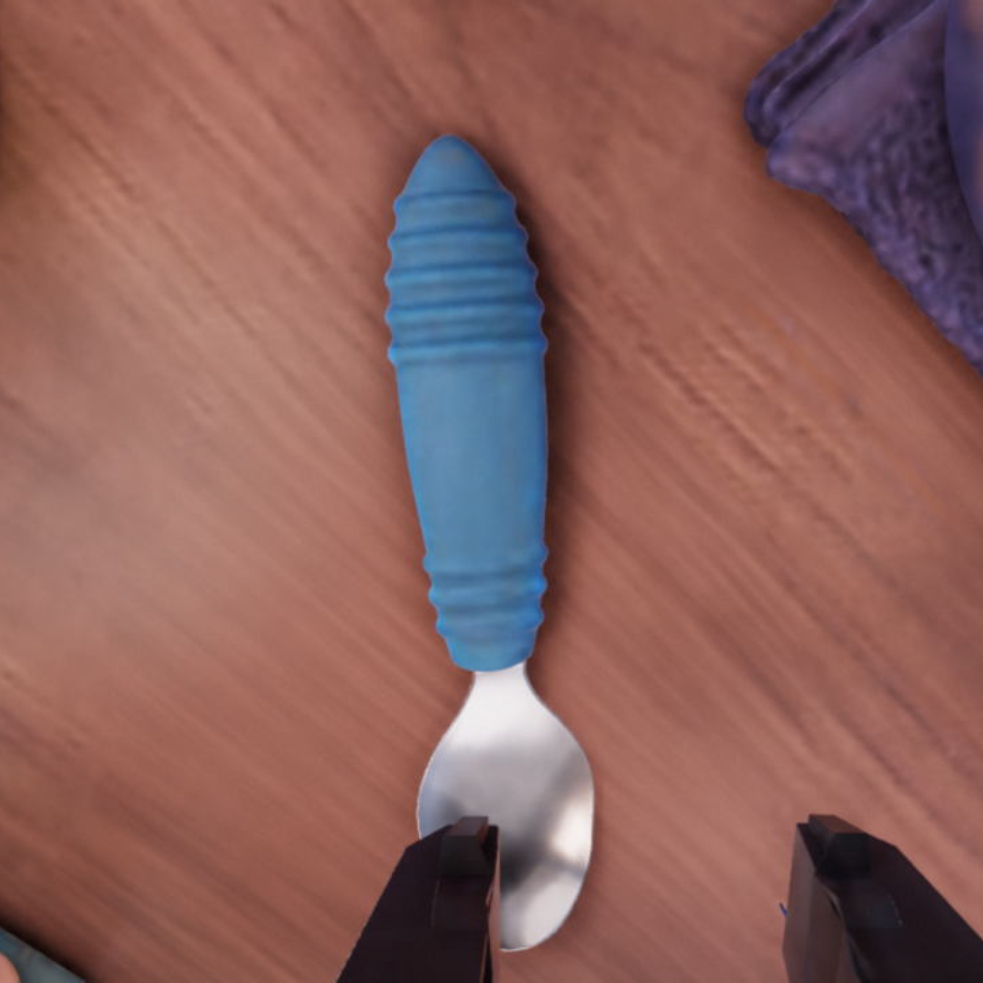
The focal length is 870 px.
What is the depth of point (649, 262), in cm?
13.8
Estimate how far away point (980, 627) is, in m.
0.15
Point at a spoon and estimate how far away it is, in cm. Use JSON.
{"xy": [464, 501], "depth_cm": 12.9}
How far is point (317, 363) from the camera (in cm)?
14.1
